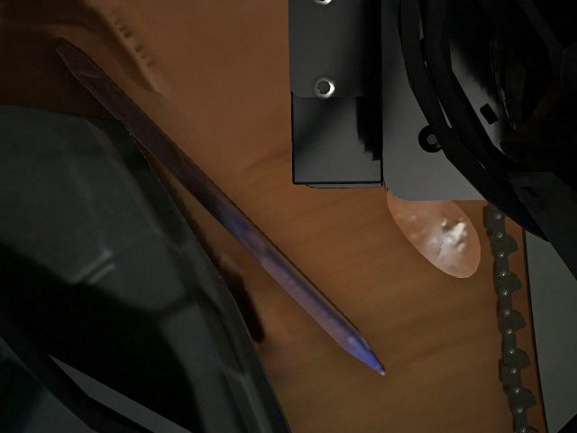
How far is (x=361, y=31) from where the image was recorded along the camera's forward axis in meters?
0.501

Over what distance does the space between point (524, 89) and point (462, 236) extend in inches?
13.23

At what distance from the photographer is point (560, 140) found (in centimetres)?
32.6

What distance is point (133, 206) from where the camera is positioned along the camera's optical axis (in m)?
0.658

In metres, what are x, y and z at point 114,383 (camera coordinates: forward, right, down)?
(0.634, -0.048, 0.046)

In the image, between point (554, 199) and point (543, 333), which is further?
point (543, 333)

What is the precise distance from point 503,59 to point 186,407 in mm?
227

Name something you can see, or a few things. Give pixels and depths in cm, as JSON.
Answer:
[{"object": "saw chain", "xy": [508, 325], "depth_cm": 70.0}, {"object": "pen", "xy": [105, 91], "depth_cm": 73.2}]

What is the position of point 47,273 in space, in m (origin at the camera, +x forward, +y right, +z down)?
(0.645, -0.068, 0.016)

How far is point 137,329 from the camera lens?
2.091 ft

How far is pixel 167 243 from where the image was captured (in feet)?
2.178

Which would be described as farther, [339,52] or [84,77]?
[84,77]

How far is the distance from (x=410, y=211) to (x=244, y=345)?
8.0 cm

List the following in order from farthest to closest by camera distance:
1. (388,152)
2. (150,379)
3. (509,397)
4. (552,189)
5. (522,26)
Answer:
(509,397) → (150,379) → (388,152) → (522,26) → (552,189)

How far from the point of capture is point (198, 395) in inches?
24.96

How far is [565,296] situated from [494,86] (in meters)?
0.230

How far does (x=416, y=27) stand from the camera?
0.358m

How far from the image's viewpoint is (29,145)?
2.163 ft
